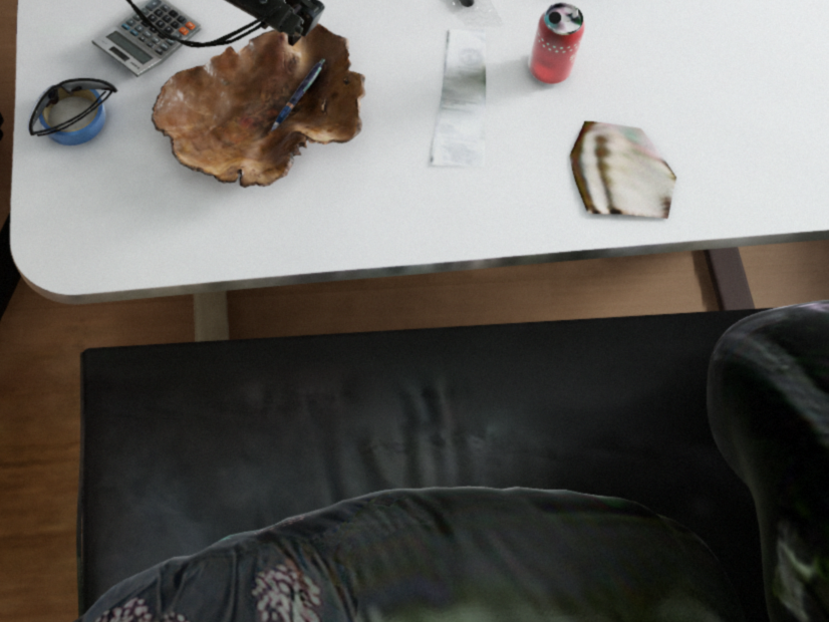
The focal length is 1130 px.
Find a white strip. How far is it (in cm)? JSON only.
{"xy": [466, 63], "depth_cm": 171.4}
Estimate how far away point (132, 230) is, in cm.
158.0
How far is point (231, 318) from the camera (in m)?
2.31
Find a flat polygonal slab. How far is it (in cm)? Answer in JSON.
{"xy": [629, 161], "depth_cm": 161.6}
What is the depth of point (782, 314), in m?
1.57
